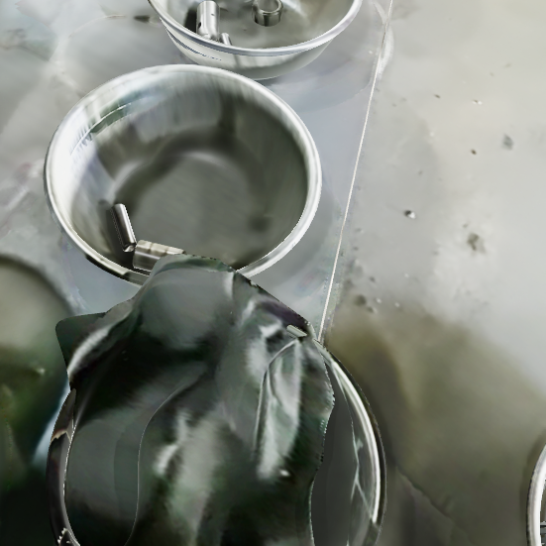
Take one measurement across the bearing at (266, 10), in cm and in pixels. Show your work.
Physical size ≈ 3.2 cm
Endpoints: (251, 10), (282, 10)
Size in the image = 282 - 251 = 31 px
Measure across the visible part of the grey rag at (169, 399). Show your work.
Physical size ≈ 16.8 cm
Endpoints: (75, 399), (334, 399)
Size in the image = 334 - 75 = 259 px
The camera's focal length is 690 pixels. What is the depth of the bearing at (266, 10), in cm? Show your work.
Distance = focal length * physical size / size in the image = 690 * 3.2 / 31 = 71.2 cm
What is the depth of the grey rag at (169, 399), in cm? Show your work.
Distance = focal length * physical size / size in the image = 690 * 16.8 / 259 = 44.8 cm
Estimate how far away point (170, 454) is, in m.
0.41
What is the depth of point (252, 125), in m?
0.62
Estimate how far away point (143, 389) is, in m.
0.44
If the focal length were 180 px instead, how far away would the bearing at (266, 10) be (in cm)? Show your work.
Distance = focal length * physical size / size in the image = 180 * 3.2 / 31 = 18.6 cm
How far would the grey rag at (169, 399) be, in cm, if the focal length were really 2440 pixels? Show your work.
Distance = focal length * physical size / size in the image = 2440 * 16.8 / 259 = 158.3 cm
